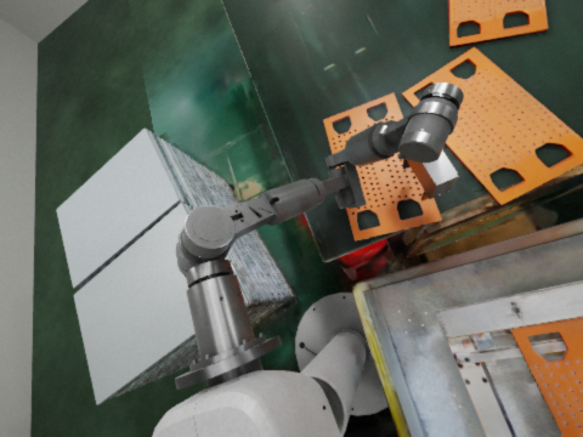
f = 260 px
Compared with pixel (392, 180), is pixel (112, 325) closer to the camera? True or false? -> False
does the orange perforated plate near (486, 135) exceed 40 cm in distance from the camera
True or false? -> True
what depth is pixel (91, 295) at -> It's 107.2 cm away.
